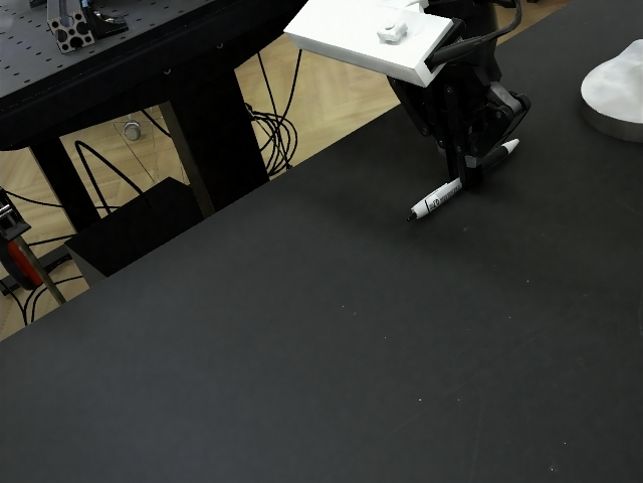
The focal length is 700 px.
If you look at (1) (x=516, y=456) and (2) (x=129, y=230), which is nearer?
(1) (x=516, y=456)

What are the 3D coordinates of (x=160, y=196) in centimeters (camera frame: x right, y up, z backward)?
(-29.0, 8.0, -125.5)

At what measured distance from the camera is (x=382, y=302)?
51.3 cm

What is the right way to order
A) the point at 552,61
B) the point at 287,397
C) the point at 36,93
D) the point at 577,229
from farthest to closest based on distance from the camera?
1. the point at 552,61
2. the point at 36,93
3. the point at 577,229
4. the point at 287,397

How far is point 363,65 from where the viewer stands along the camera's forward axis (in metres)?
0.460

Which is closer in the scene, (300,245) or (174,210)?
(300,245)

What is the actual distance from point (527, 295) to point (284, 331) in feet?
0.575

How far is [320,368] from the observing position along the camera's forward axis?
476mm

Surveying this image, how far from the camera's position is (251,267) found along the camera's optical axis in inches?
23.00

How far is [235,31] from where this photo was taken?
0.668 meters

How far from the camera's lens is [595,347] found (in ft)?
1.429

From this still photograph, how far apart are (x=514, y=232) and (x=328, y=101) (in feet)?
6.585

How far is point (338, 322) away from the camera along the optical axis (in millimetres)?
508

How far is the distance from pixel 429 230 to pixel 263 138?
6.109 feet

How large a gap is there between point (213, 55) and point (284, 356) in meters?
0.369

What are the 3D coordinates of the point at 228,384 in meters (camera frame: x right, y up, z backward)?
(-0.065, -0.099, -0.485)

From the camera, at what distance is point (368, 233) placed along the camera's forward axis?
0.582 m

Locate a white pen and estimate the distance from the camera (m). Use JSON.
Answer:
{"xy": [435, 196], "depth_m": 0.583}
